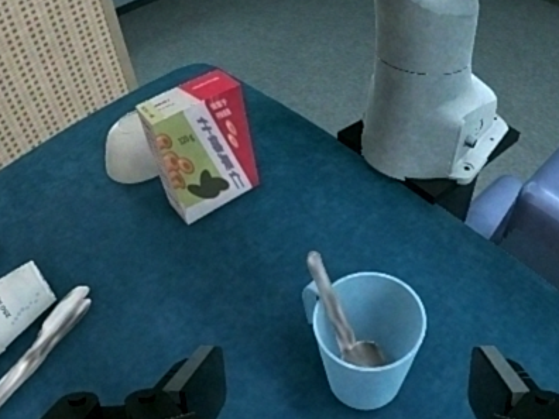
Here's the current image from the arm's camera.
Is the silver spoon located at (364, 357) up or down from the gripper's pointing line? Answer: In the tool frame, pointing straight at the silver spoon located at (364, 357) requires the gripper to move down.
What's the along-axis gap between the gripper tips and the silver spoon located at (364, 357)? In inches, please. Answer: Around 8.5 in to go.
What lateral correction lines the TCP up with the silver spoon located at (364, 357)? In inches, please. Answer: 0.6 in to the right to line up with the silver spoon located at (364, 357).
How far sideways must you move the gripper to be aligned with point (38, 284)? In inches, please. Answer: 12.9 in to the left.
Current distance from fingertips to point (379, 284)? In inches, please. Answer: 7.1 in from the fingertips.
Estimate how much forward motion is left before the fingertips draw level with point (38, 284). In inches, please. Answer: About 9.1 in, forward only.
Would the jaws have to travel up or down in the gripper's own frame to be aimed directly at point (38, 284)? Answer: In the gripper's frame, pointing straight at point (38, 284) requires the gripper to move down.
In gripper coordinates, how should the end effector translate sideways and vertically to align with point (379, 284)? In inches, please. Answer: To line the gripper up with point (379, 284) in its own frame, it should move 0.9 in to the right and 0.6 in down.
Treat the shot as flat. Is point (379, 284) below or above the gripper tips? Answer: In the shot, point (379, 284) is above the gripper tips.
